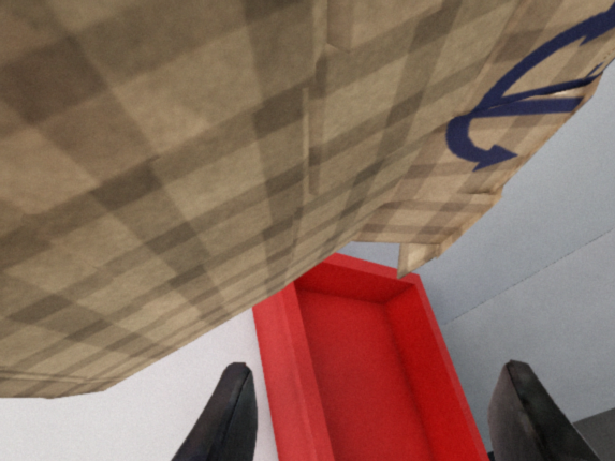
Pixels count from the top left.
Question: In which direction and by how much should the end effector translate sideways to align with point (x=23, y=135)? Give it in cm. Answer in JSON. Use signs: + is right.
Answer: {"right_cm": -6.2}

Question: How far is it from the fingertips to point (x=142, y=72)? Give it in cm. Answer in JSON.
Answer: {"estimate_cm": 8.5}

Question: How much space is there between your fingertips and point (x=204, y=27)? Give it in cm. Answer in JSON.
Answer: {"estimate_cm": 8.6}

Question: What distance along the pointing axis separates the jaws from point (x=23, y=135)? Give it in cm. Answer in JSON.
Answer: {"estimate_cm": 0.7}

